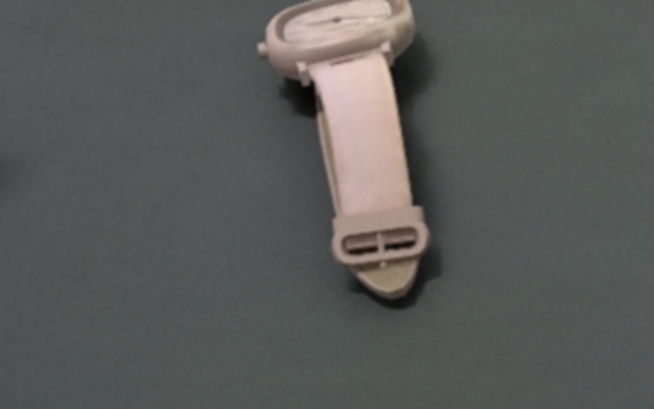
The pink watch @ (320,52) closer than 30cm to the lens?
Options: No | Yes
No
how far apart the spot at (377,32) and the spot at (484,64)
Options: 1.5cm | 2.9cm
2.9cm
What's the camera depth reading for the spot at (484,64)?
Options: 56.4cm | 29.2cm | 108.7cm | 209.6cm
56.4cm
